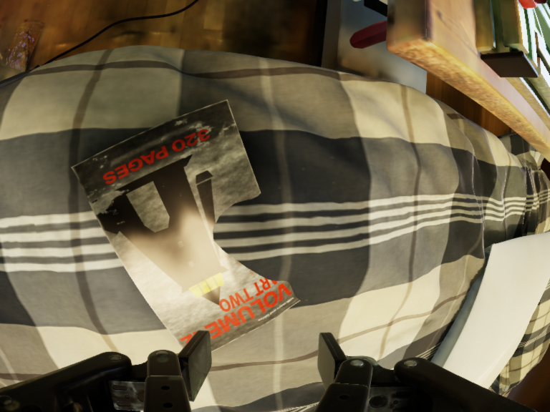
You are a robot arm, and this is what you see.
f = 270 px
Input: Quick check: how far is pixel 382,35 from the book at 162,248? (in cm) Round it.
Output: 29 centimeters
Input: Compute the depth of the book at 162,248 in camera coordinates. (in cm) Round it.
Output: 16 centimeters
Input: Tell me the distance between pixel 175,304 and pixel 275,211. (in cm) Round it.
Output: 10 centimeters
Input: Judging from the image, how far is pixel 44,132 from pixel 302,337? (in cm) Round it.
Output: 29 centimeters
